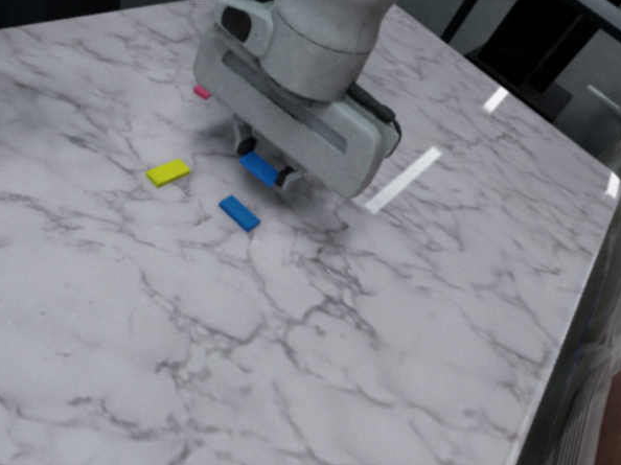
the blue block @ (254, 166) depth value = 20.6 in
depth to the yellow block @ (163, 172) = 20.8 in
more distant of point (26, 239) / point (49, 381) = point (26, 239)
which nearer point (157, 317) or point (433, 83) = point (157, 317)
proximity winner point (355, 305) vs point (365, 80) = point (355, 305)
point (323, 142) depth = 17.9 in
